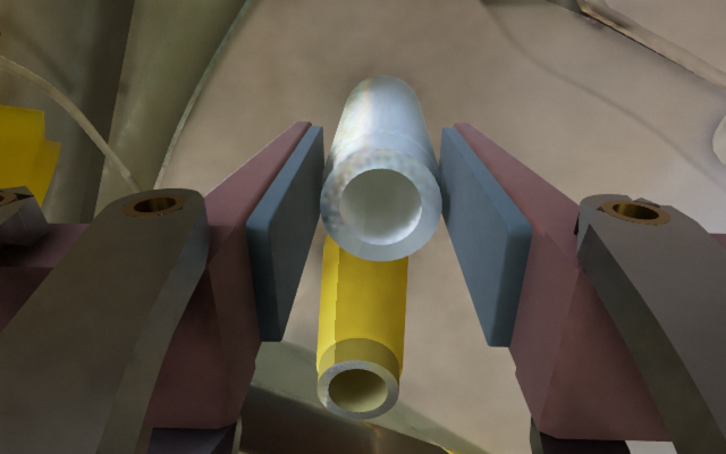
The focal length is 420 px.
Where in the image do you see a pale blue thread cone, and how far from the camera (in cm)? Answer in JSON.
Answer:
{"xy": [398, 162], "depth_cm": 8.8}

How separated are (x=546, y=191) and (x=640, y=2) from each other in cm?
20.2

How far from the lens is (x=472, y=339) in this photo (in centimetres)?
29.8

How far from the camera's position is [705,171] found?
0.240 metres

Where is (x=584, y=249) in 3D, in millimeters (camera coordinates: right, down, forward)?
(21, 2, 39)

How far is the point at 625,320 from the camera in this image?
3.0 centimetres

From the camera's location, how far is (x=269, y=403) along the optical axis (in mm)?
378

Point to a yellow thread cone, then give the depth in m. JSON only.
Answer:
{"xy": [359, 316], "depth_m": 0.175}

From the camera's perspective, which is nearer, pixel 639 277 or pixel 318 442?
pixel 639 277

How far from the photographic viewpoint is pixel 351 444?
38.0 centimetres

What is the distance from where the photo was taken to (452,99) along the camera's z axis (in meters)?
0.226

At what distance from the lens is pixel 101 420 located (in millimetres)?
19

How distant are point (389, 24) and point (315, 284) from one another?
159 millimetres

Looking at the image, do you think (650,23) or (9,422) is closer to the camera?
(9,422)

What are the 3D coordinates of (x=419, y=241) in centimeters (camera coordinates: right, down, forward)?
(1.3, 0.3, 9.6)

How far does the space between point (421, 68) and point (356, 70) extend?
0.034 m

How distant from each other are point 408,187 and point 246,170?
6.5 centimetres

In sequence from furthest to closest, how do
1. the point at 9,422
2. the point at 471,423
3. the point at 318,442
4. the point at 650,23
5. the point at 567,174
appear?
the point at 318,442 > the point at 471,423 > the point at 567,174 > the point at 650,23 > the point at 9,422

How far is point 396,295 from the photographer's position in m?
0.197
